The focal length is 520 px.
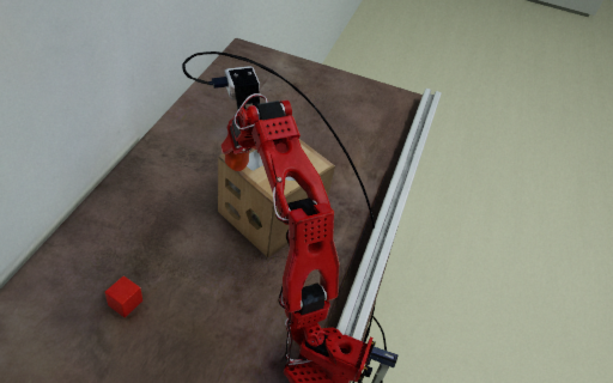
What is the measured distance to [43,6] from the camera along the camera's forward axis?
0.718m

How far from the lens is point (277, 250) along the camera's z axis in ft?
2.962

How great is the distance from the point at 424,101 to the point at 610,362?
3.752ft

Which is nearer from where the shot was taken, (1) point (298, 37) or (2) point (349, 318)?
(2) point (349, 318)

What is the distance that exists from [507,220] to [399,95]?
1.031 meters

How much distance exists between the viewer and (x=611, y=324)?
5.857 feet

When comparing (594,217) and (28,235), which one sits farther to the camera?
(594,217)

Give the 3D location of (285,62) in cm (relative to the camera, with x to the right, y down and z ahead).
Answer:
(-5.3, -32.5, 131.5)

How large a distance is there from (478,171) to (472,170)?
26 mm

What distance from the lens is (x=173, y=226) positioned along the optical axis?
3.005 feet

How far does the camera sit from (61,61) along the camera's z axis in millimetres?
789

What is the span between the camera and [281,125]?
64.3 centimetres

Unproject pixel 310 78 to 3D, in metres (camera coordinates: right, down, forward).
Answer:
(0.010, -0.278, 1.282)

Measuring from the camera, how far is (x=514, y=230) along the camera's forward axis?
2.035 meters

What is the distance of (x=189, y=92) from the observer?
1.183m

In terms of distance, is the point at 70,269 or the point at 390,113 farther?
the point at 390,113

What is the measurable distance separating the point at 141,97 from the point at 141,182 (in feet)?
0.623
